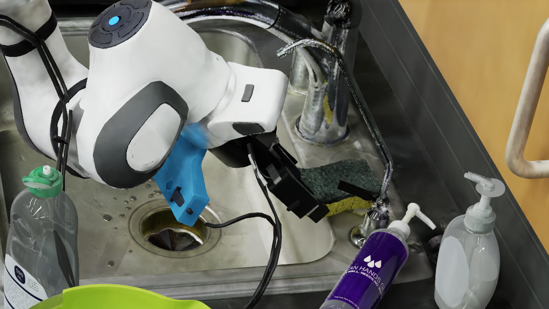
**How far back from the lens is the clear dish soap bottle at pixel x=49, y=252? Answer in a sentence.**
The clear dish soap bottle at pixel x=49, y=252 lies at roughly 122 centimeters from the camera.

**Distance between the purple bottle at pixel x=380, y=266 and the small water tap spout at pixel x=282, y=52 please
Answer in a sentence.**
The direct distance between the purple bottle at pixel x=380, y=266 and the small water tap spout at pixel x=282, y=52 works out to 24 centimeters.

**From the camera, how far is the small water tap spout at pixel x=282, y=52? Answer in a sentence.**
Measured from the camera, the small water tap spout at pixel x=282, y=52 is 144 centimeters away.

**dist the spot at pixel x=274, y=13 to the clear dish soap bottle at pixel x=49, y=252? Answer in a sentence.**
The distance of the spot at pixel x=274, y=13 from the clear dish soap bottle at pixel x=49, y=252 is about 46 centimeters.

